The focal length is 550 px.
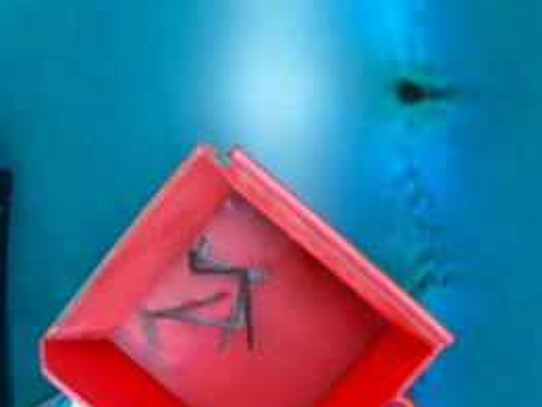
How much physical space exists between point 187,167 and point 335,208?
8.4cm

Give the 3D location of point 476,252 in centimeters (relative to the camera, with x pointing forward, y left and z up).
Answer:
(27.3, -10.7, -2.5)

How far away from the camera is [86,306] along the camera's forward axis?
232 mm

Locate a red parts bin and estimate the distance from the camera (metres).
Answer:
(140, 370), 0.262 metres

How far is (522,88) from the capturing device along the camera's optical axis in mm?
274

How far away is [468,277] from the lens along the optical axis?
273 mm

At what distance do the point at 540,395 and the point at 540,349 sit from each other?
27mm

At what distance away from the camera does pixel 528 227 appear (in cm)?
27.4

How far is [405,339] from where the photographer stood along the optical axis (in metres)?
0.234

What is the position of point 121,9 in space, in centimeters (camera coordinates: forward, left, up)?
(27.5, 7.9, 10.3)

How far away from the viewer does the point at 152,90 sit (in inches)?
10.81

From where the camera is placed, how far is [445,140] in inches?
10.79

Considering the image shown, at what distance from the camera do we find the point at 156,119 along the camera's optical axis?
274 mm
